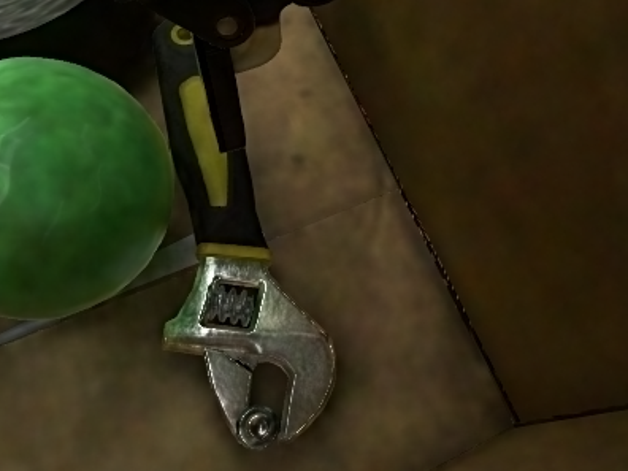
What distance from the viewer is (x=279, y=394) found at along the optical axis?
0.751 ft

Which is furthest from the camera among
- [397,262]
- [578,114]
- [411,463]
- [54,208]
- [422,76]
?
[397,262]

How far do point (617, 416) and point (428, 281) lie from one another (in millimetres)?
97

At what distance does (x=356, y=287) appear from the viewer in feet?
0.795

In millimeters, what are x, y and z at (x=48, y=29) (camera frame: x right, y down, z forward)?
(-89, -69, 216)

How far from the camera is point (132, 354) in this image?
0.228 meters

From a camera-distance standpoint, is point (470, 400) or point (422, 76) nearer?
point (422, 76)

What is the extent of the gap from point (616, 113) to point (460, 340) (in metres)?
0.129

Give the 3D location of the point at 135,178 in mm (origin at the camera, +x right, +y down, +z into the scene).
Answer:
(-51, -16, 186)

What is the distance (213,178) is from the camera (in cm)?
23.4

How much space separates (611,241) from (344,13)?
0.482 ft

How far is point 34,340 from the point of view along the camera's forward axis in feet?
0.741

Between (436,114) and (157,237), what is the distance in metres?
0.096

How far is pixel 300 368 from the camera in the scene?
21.9cm

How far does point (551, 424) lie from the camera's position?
0.197 meters

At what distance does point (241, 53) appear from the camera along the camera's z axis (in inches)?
5.57

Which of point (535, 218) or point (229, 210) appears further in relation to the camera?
point (229, 210)

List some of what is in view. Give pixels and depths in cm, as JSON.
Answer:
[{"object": "shifting spanner", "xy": [306, 363], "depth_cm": 22.0}, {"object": "round green fruit", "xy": [43, 203], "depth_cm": 16.9}]
